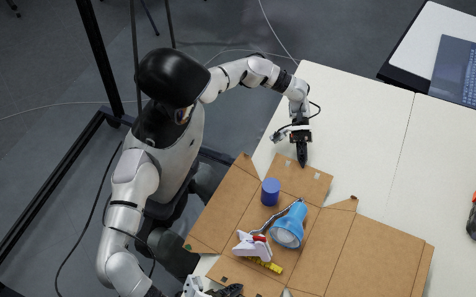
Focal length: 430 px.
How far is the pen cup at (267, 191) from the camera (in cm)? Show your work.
True span ≈ 4.9 cm
Endpoints: (261, 190), (279, 193)
Span in pixels = √((279 − 261)² + (193 − 190)²) = 18 px
Depth = focal length × true span ÷ span in pixels = 430 × 4.9 ÷ 18 = 117.1 cm
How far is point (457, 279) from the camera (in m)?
1.09
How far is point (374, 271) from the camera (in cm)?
103.6
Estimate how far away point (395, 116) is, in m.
1.41
